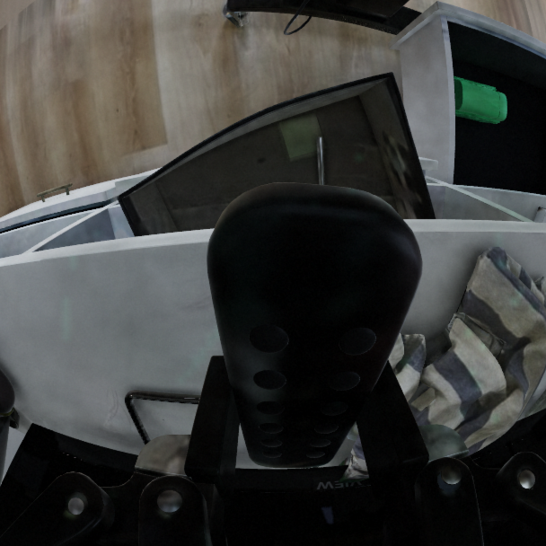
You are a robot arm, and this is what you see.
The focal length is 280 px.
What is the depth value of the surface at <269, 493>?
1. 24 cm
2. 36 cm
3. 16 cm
1
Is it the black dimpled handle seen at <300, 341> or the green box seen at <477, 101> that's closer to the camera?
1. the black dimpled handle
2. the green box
1
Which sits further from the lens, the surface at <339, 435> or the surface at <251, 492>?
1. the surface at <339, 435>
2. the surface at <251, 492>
2
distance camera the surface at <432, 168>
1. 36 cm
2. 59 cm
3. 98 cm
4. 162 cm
1
